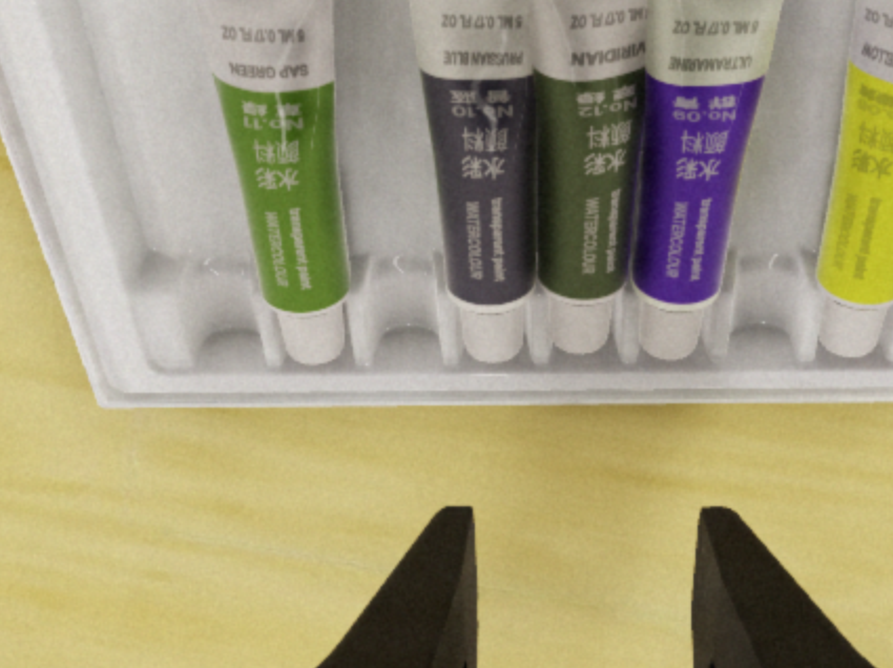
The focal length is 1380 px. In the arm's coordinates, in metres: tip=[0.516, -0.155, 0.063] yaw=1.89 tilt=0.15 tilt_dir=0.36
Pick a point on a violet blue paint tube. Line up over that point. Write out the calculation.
Violet blue paint tube: at (702, 95)
Where the gripper would land: (575, 177)
Error right in the image ≈ 0.015 m
Error up in the image ≈ 0.011 m
Image right, in the arm's axes = (cos(yaw), sin(yaw)) = (cos(1.89), sin(1.89)) = (-0.314, 0.949)
Image up, in the arm's axes = (-sin(yaw), cos(yaw)) = (-0.949, -0.314)
Move = error right × image right + error up × image up = 0.015 × (-0.314, 0.949) + 0.011 × (-0.949, -0.314) = (-0.015, 0.011) m
New position = tip + move = (0.516, -0.155) + (-0.015, 0.011) = (0.501, -0.144) m
Length of the move = √((-0.015)² + 0.011²) = 0.019 m
Lined up before moving (within 0.02 m)? 0.019 < 0.02, so yes
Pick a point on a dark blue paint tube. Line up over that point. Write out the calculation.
Dark blue paint tube: at (454, 1)
Where the gripper would land: (575, 177)
Error right in the image ≈ -0.014 m
Error up in the image ≈ 0.021 m
Image right, in the arm's axes = (cos(yaw), sin(yaw)) = (cos(1.89), sin(1.89)) = (-0.314, 0.949)
Image up, in the arm's axes = (-sin(yaw), cos(yaw)) = (-0.949, -0.314)
Move = error right × image right + error up × image up = -0.014 × (-0.314, 0.949) + 0.021 × (-0.949, -0.314) = (-0.016, -0.020) m
New position = tip + move = (0.516, -0.155) + (-0.016, -0.020) = (0.500, -0.175) m
Length of the move = √((-0.016)² + (-0.020)²) = 0.026 m
Lined up before moving (within 0.02 m)? 0.026 ≥ 0.02, so no
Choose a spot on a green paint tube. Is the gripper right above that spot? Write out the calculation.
Green paint tube: at (272, 38)
Where the gripper would land: (575, 177)
Error right in the image ≈ -0.036 m
Error up in the image ≈ 0.018 m
Image right, in the arm's axes = (cos(yaw), sin(yaw)) = (cos(1.89), sin(1.89)) = (-0.314, 0.949)
Image up, in the arm's axes = (-sin(yaw), cos(yaw)) = (-0.949, -0.314)
Move = error right × image right + error up × image up = -0.036 × (-0.314, 0.949) + 0.018 × (-0.949, -0.314) = (-0.006, -0.040) m
New position = tip + move = (0.516, -0.155) + (-0.006, -0.040) = (0.510, -0.195) m
Length of the move = √((-0.006)² + (-0.040)²) = 0.040 m
Lined up (within 0.02 m)? 0.040 ≥ 0.02, so no
